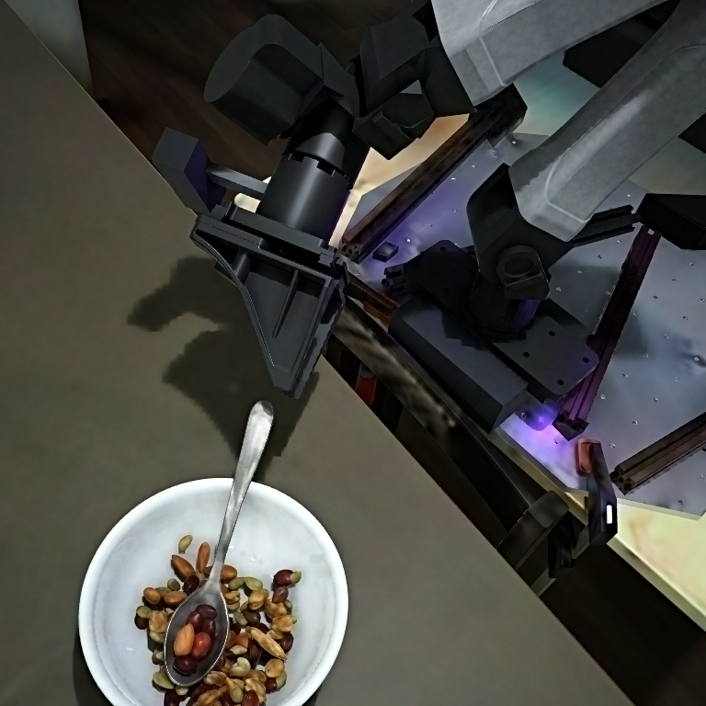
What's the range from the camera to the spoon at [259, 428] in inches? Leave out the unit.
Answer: 20.8
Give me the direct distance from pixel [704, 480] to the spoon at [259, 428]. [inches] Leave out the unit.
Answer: 17.6
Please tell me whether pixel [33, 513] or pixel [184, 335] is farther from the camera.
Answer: pixel [184, 335]
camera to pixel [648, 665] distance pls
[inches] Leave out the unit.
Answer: 57.9
